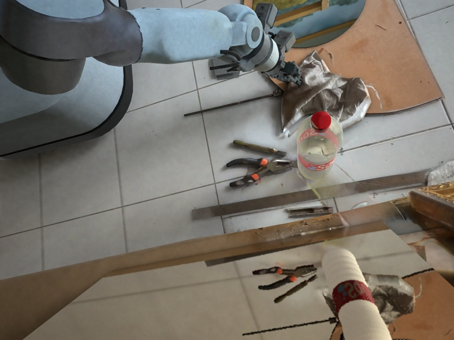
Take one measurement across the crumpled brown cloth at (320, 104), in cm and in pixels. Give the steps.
True size ~ 20.6 cm
Opposite edges: (287, 84), (353, 124)
Size in the image = sqrt((353 - 287)**2 + (124 - 84)**2) = 77 px
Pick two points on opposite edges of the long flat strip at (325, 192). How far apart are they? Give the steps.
True size ~ 60.5 cm
Opposite edges: (192, 215), (428, 175)
Size in the image = sqrt((428 - 192)**2 + (215 - 175)**2) = 239 px
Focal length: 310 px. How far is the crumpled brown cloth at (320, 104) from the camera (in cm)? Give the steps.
Distance from the camera = focal length * true size / size in the image = 310 * 20.6 / 77 = 82.9 cm
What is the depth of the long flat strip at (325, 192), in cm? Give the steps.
Distance from the camera = focal length * true size / size in the image = 310 * 60.5 / 239 = 78.5 cm
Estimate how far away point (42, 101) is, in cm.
77.4
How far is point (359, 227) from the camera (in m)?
0.64
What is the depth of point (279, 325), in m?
0.38
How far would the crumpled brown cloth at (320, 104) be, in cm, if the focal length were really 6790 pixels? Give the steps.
Distance from the camera = focal length * true size / size in the image = 6790 * 20.6 / 77 = 1816.5 cm
